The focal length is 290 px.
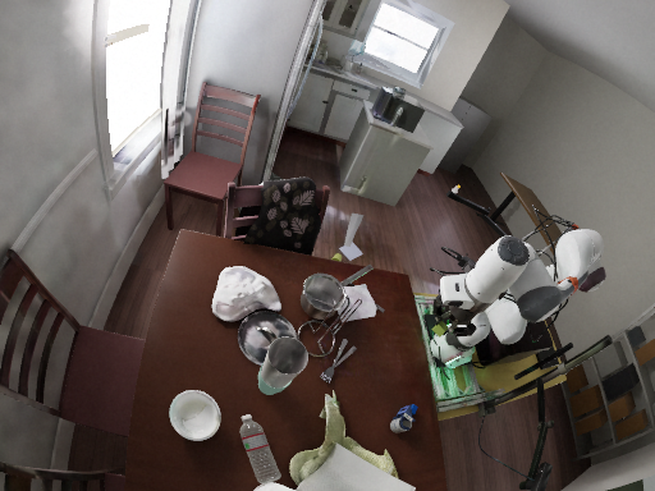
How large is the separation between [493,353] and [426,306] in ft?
1.218

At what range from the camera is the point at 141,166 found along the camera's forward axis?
1.471 m

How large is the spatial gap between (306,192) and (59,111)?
1021mm

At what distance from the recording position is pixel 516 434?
1630 mm

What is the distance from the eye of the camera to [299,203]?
1125mm

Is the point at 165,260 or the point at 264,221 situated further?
the point at 165,260

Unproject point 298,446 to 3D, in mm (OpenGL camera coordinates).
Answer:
(-81, -570, -676)

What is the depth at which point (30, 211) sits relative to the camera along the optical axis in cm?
60.0

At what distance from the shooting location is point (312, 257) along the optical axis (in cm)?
116.7

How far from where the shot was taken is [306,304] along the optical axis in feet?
3.134

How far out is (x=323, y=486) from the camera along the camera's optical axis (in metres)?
0.577

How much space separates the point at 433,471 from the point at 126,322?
1.685 metres

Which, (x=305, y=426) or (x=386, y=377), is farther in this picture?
(x=386, y=377)

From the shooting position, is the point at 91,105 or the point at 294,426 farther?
the point at 91,105

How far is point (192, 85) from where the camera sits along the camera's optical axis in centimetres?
158.1

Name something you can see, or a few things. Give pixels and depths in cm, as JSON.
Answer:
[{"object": "white cloth", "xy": [237, 284], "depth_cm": 92.0}, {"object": "chair", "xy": [97, 376], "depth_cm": 78.3}, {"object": "tall cup", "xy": [292, 356], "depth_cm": 67.0}, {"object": "white dish", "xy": [191, 404], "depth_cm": 63.3}, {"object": "pale green cloth", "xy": [307, 462], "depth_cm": 63.5}]

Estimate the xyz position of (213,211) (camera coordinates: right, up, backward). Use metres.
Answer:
(-0.899, 0.266, -2.136)

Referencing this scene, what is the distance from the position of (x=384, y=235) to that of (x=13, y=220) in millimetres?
2609
